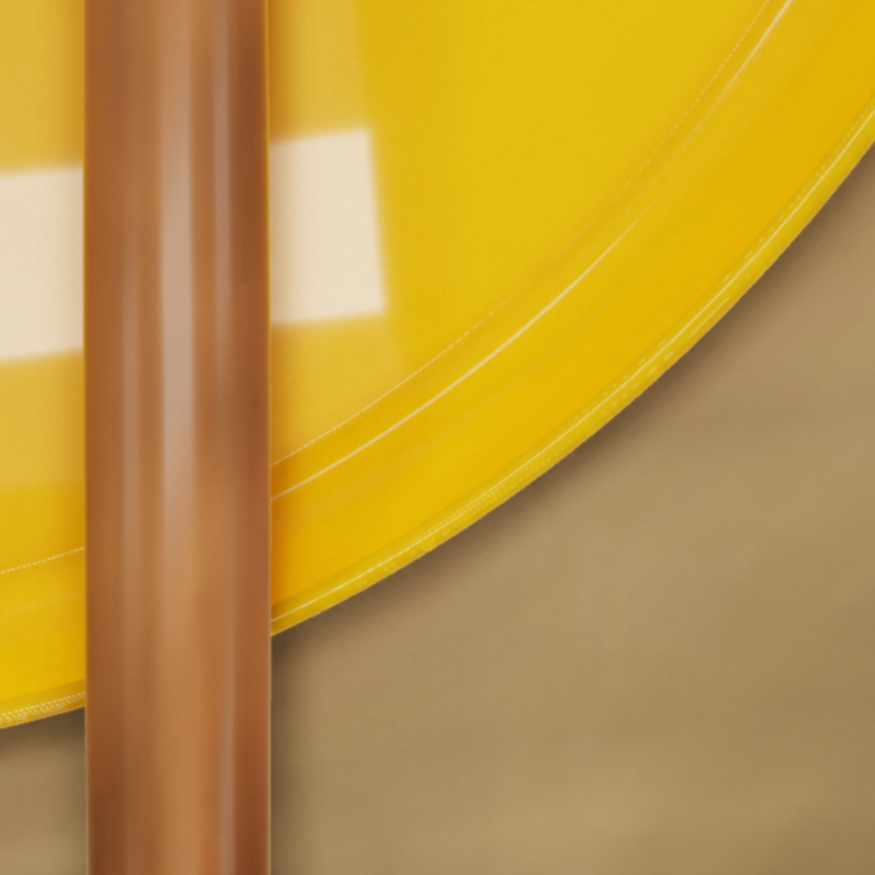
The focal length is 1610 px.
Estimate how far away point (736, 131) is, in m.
0.099
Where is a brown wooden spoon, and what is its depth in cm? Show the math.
Location: (160, 336)
Edge pixels: (85, 635), (270, 635)
Apparent span = 270 - 85 = 185 px
Physical span ≈ 1.1 cm
Distance from the camera = focal length * physical span / apparent span = 1610 * 1.1 / 185 = 9.6 cm
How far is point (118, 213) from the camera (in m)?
0.089
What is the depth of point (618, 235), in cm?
10.2
